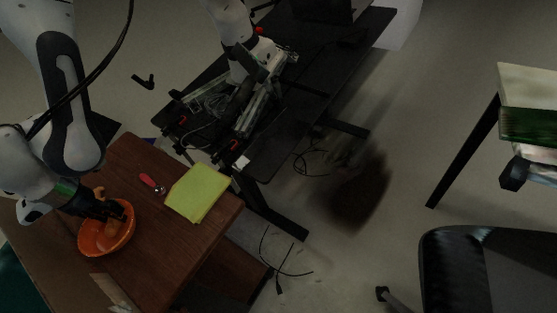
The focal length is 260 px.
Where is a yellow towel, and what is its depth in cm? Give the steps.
Position in the image: (194, 199)
Endpoints: (179, 213), (213, 168)
Apparent size = √((213 − 179)² + (213 − 168)²) = 56 px
Real size ≈ 15.8 cm
Distance = focal length × real size ÷ apparent size = 260 × 15.8 ÷ 56 = 73.4 cm
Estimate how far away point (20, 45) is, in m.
0.42
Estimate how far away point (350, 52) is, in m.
1.03
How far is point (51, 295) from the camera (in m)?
0.51
